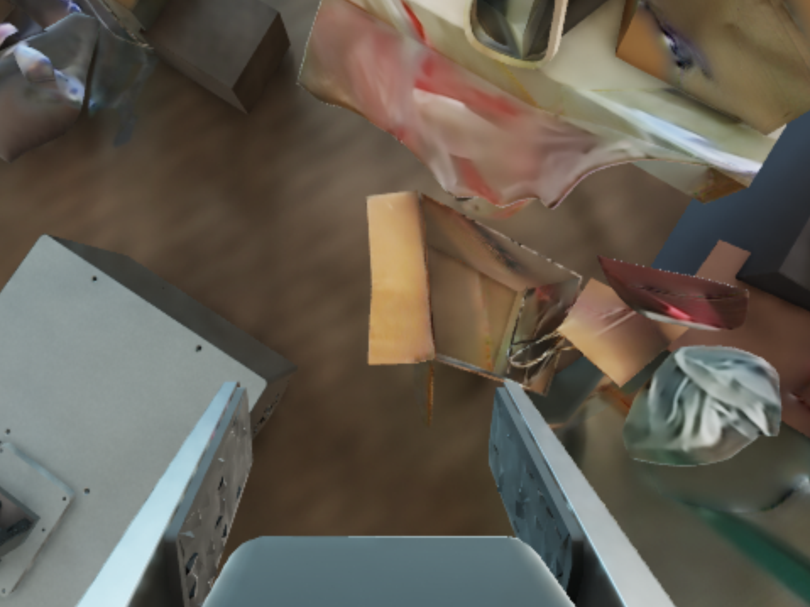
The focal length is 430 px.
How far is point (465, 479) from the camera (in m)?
1.046
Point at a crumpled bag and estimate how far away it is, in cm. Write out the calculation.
Position in the image: (729, 398)
Endpoints: (701, 347), (701, 464)
Size in the image = 464 − 347 = 117 px
Actual size ≈ 16.4 cm
Depth = focal length × actual size ÷ size in the image = 430 × 16.4 ÷ 117 = 60.3 cm
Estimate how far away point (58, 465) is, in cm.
77.9
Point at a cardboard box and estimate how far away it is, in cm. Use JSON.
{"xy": [719, 17], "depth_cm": 33.5}
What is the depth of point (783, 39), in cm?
32.1
